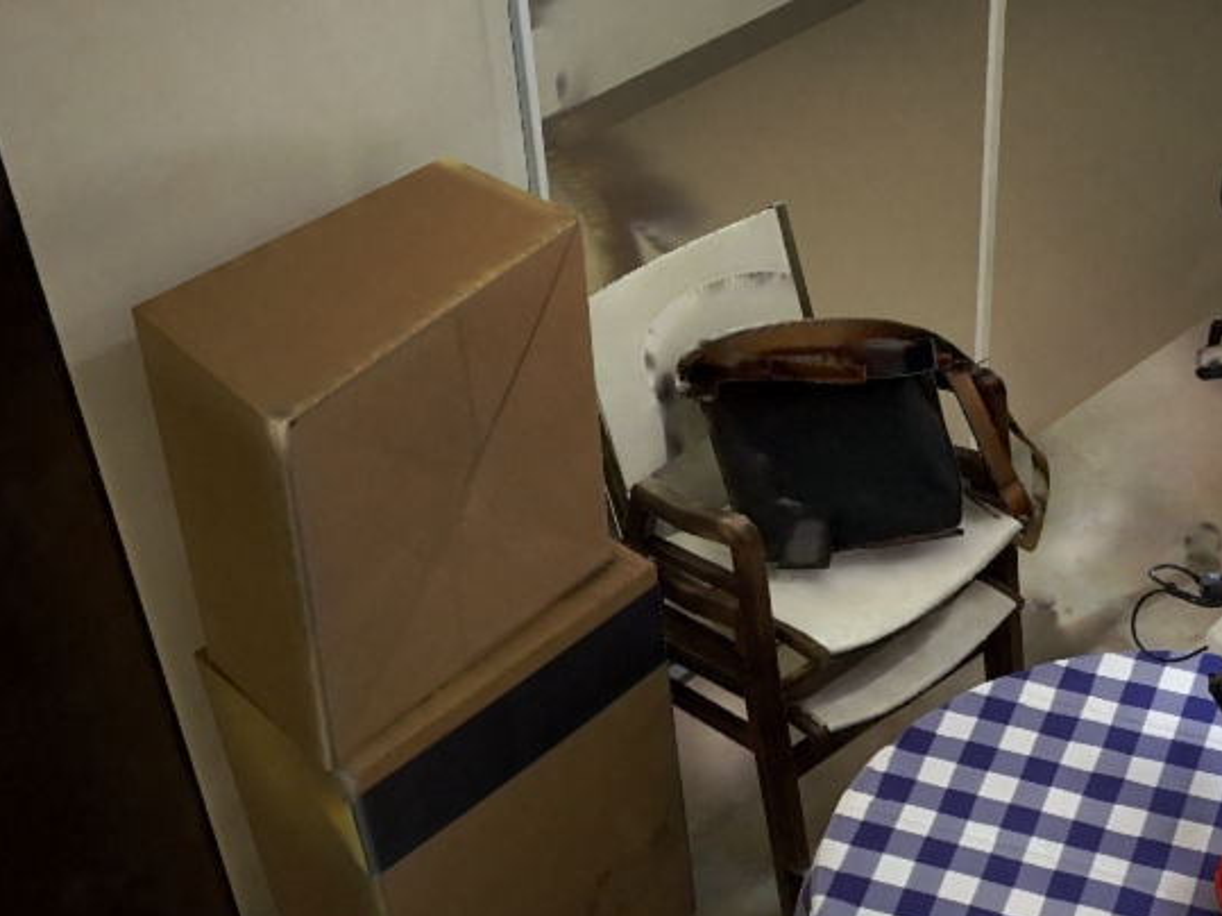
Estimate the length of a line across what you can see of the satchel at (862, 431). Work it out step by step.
Real size ≈ 35.1 cm
Endpoints: (854, 317), (872, 550)
Apparent size = √((872 - 854)² + (550 - 317)²) = 234 px
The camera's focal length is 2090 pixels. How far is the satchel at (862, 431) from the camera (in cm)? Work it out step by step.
Distance from the camera = focal length × real size / apparent size = 2090 × 35.1 / 234 = 313.5 cm
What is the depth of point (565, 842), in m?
3.037
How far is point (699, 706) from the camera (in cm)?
324.8
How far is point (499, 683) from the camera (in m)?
2.763
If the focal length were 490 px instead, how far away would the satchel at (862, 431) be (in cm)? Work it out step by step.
Distance from the camera = focal length × real size / apparent size = 490 × 35.1 / 234 = 73.5 cm
